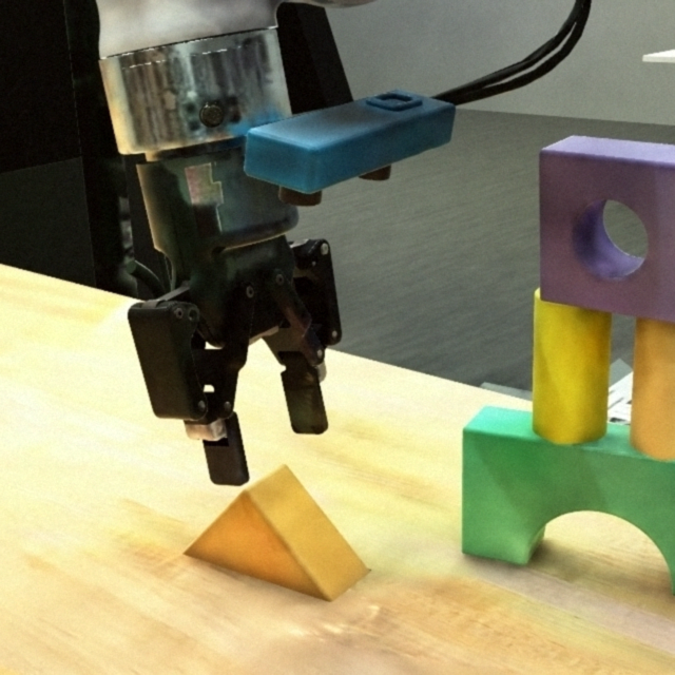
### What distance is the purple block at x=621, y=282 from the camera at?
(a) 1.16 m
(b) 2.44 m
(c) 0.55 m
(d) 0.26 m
c

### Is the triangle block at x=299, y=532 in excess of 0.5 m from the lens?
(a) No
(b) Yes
b

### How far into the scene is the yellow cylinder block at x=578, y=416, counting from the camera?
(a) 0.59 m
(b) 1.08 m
a

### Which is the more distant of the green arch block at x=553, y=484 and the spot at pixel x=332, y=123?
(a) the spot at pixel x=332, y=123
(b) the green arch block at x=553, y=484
b

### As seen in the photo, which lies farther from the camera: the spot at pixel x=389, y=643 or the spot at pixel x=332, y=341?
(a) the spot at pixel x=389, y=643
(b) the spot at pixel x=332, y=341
b

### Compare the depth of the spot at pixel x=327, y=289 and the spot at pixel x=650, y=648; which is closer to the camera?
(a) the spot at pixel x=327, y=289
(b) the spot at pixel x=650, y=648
b

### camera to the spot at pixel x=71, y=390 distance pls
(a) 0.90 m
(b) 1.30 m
a

